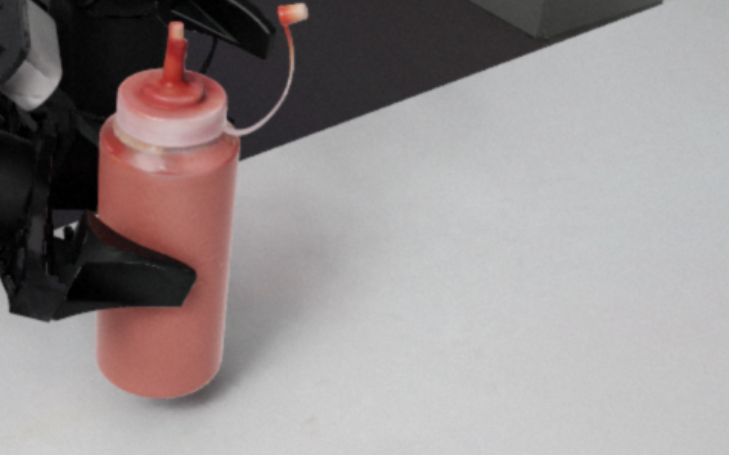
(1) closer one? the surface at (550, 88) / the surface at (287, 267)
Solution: The surface at (287, 267).
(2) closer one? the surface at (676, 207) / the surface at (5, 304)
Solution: The surface at (5, 304).
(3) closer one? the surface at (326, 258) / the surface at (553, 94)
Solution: The surface at (326, 258).
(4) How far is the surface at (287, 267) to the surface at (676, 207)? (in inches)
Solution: 11.7 inches.
